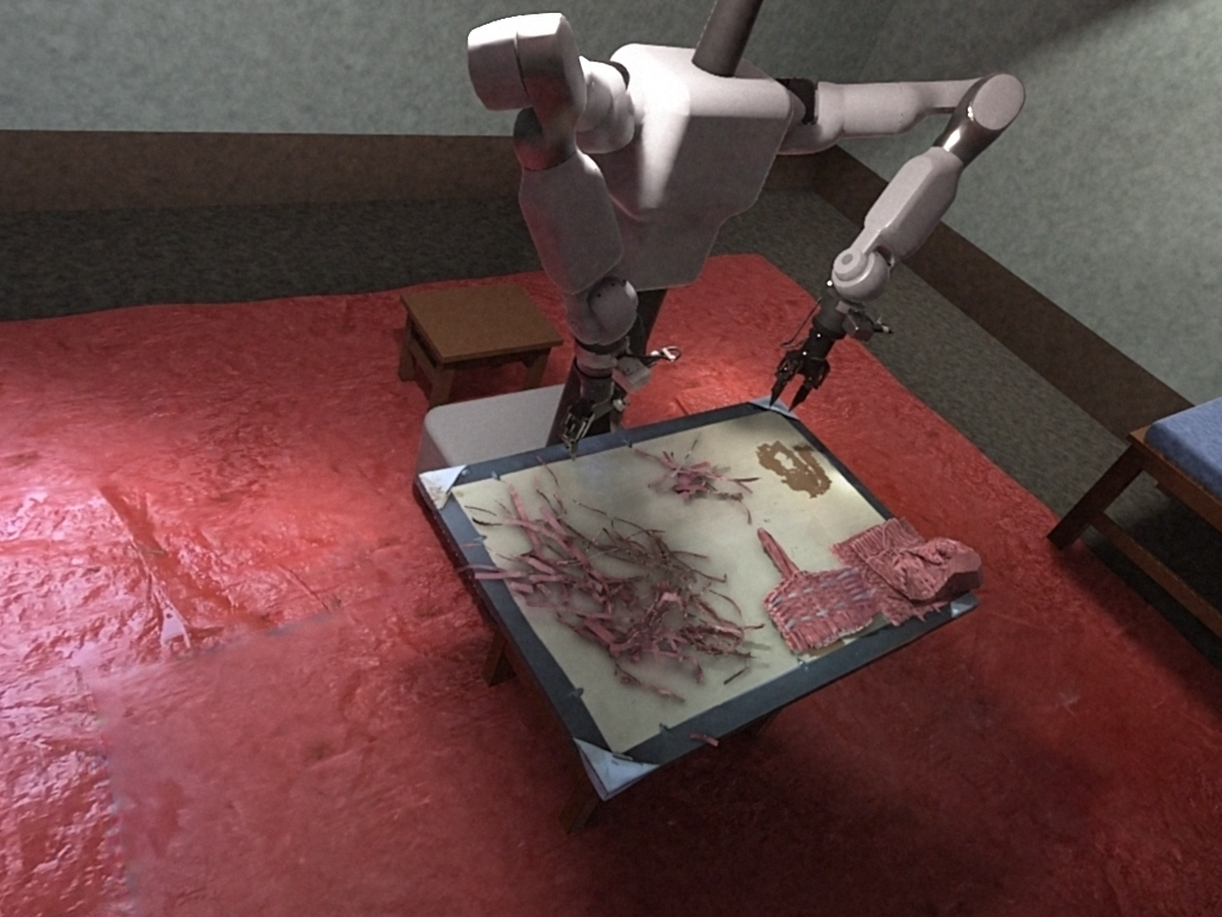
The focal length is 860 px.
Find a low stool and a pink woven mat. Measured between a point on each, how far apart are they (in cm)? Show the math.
Low stool: at (507, 329), depth ≈ 228.0 cm
Pink woven mat: at (888, 601), depth ≈ 154.2 cm
Gap across the image ≈ 94.6 cm
Depth gap = 228.0 − 154.2 = 73.8 cm
Total distance = √(gap across the image² + depth gap²) = √(94.6² + 73.8²) = 120.0 cm
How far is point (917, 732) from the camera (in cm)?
203.2
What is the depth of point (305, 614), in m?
1.805
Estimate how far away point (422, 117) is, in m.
2.969
